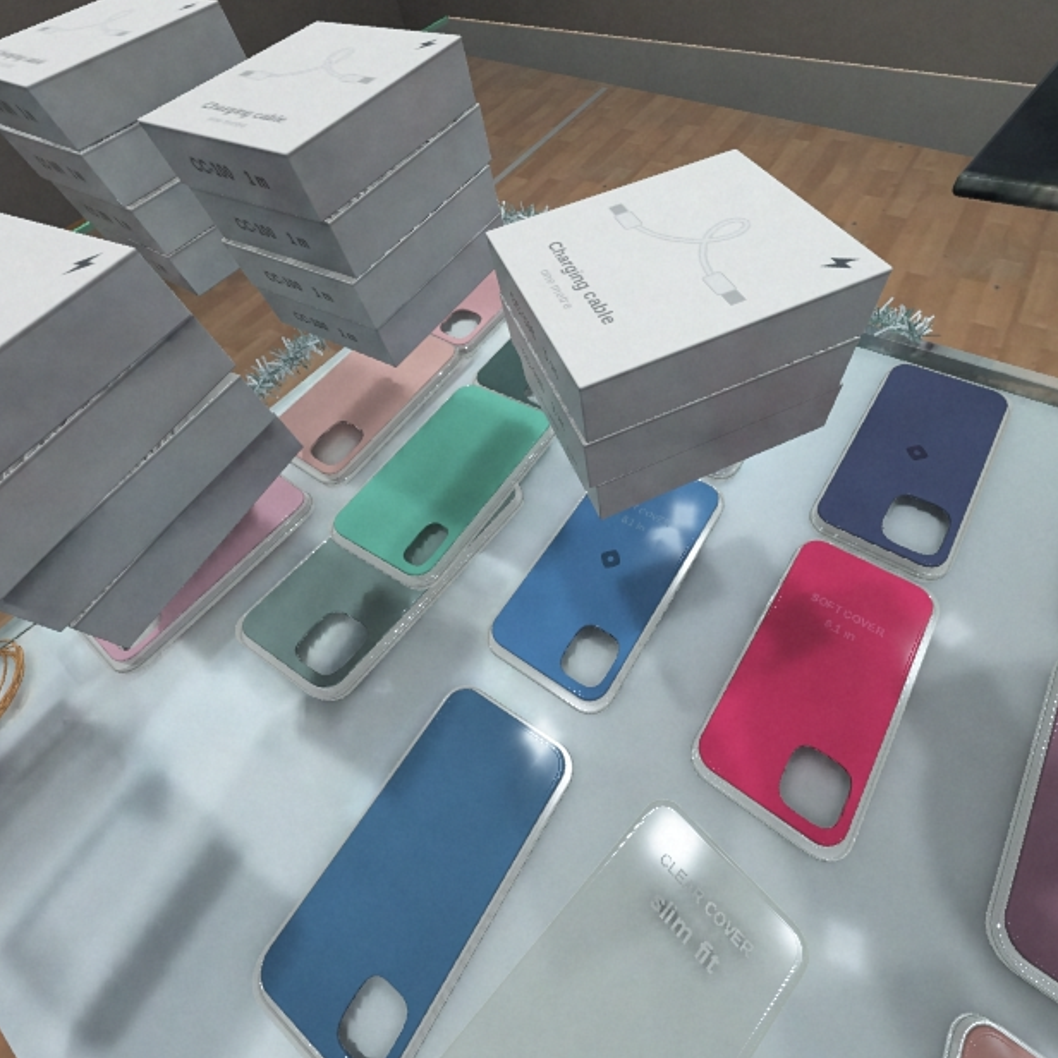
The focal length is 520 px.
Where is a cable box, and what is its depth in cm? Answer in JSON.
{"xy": [177, 466], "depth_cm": 14.7}
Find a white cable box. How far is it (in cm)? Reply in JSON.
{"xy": [663, 268], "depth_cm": 12.9}
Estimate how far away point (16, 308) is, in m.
0.11
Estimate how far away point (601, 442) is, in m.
0.13
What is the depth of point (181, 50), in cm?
20.3
